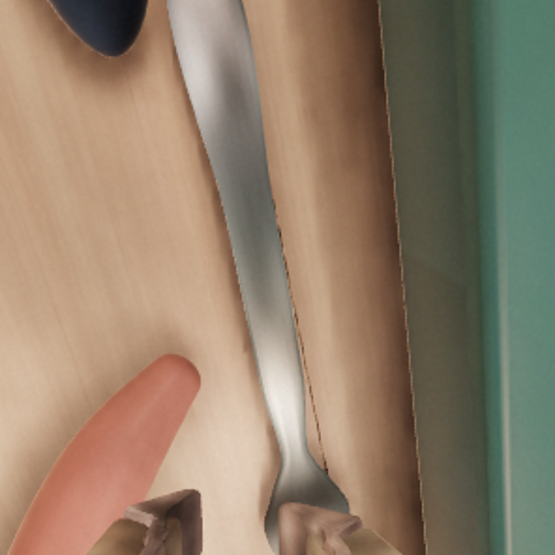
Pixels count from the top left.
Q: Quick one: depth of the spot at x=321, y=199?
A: Around 6.5 inches
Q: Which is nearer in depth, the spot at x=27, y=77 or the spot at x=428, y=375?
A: The spot at x=27, y=77
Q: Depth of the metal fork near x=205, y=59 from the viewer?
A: Around 5.7 inches
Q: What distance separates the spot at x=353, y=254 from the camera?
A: Around 6.7 inches
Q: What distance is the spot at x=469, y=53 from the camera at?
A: Around 3.6 inches
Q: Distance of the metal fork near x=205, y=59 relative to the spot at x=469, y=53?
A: Around 2.8 inches
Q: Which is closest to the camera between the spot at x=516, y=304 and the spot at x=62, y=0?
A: The spot at x=516, y=304
